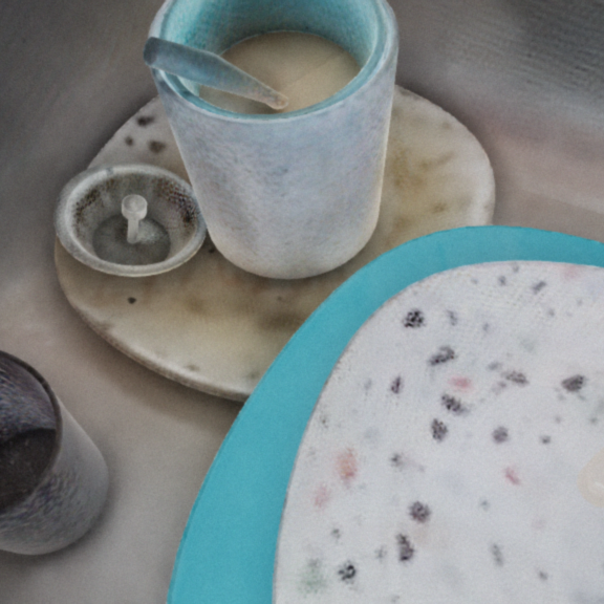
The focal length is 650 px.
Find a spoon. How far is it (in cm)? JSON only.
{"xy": [211, 70], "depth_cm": 20.9}
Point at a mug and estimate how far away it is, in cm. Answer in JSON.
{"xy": [294, 200], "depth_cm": 23.5}
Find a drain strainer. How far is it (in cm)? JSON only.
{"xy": [167, 228], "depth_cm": 29.6}
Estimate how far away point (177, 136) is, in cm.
23.2
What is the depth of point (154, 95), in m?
0.337
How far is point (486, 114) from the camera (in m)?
0.329
